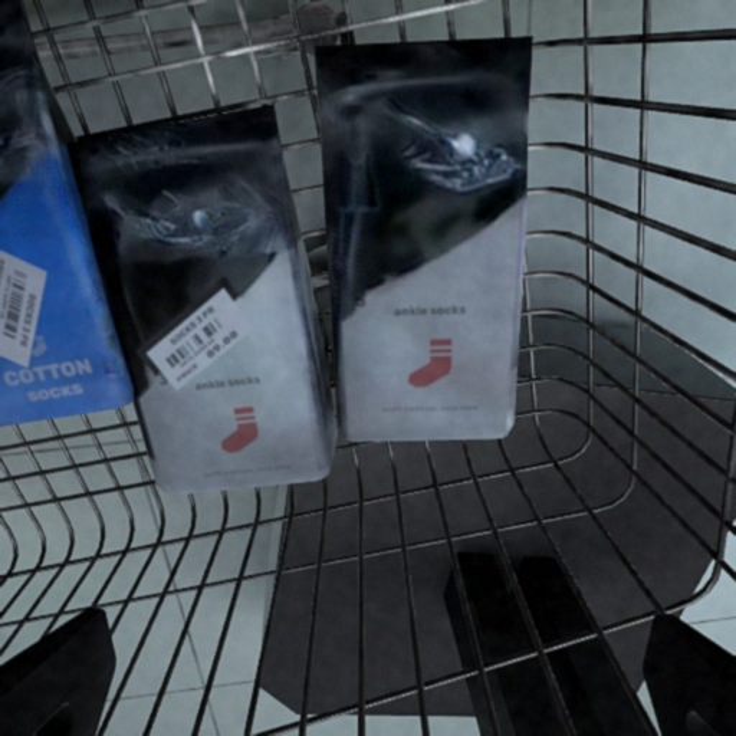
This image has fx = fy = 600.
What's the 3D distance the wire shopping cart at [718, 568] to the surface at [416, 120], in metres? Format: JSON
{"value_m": 0.235}
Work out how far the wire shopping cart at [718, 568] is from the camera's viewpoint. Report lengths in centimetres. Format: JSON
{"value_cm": 25.6}
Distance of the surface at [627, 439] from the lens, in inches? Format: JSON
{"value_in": 28.8}
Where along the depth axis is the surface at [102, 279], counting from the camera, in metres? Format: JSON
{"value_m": 0.296}
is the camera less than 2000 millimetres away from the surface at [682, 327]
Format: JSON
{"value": true}
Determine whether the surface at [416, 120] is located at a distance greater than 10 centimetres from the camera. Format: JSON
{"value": true}
